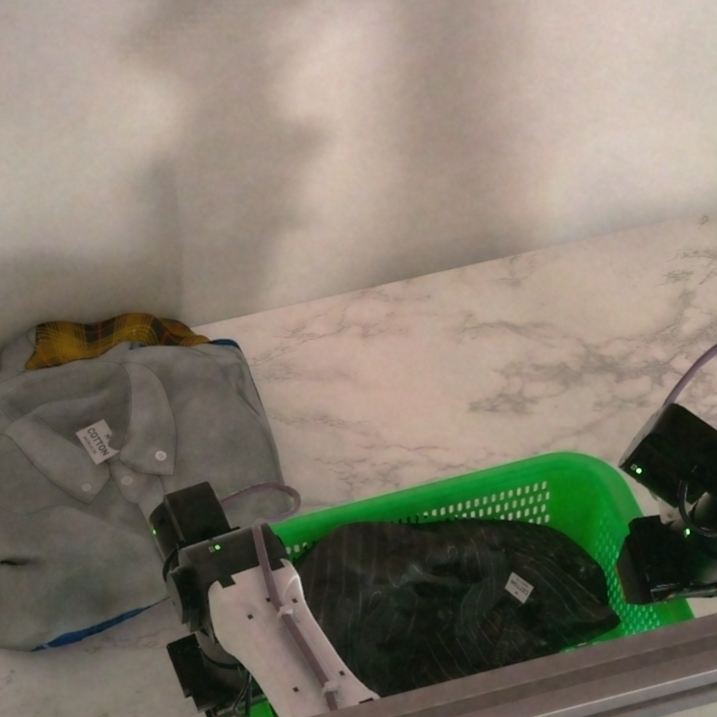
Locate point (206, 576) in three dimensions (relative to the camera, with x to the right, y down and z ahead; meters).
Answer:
(-0.108, 0.155, 2.029)

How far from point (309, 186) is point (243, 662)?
27.67 inches

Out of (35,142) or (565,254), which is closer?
(35,142)

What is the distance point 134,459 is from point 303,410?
0.235m

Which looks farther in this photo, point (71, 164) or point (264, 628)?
point (71, 164)

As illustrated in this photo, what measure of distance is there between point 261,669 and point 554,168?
33.97 inches

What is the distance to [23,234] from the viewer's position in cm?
254.2

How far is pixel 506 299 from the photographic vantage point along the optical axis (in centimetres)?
274.2

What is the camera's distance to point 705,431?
2180 millimetres

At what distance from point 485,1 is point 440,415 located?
0.396 metres

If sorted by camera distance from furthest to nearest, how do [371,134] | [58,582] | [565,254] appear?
[565,254], [371,134], [58,582]

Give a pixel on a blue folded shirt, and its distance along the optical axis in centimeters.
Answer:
(66,638), 244.5 centimeters

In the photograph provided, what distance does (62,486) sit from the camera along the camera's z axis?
2.448 m

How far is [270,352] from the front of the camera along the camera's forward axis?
2.692 m

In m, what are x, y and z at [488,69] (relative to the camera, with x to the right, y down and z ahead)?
(0.117, -0.260, 2.569)

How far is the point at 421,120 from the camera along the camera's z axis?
259.1 centimetres

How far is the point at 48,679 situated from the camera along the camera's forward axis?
245.1 centimetres

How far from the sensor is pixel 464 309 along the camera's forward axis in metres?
2.733
